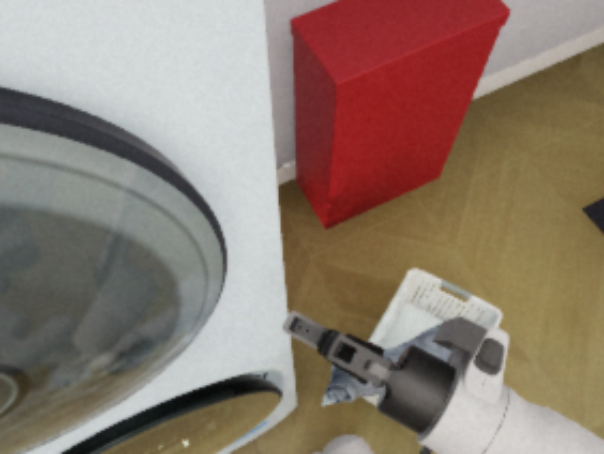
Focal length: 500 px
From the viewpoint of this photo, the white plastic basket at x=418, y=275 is 1.30 m away.
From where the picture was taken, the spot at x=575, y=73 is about 1.93 m away.
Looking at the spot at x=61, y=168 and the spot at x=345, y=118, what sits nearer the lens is the spot at x=61, y=168.
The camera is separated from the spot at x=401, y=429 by 1.29 m.
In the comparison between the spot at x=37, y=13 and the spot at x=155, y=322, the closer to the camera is the spot at x=37, y=13.
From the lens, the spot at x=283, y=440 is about 1.27 m away.
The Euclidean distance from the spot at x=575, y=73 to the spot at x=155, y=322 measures 1.97 m.
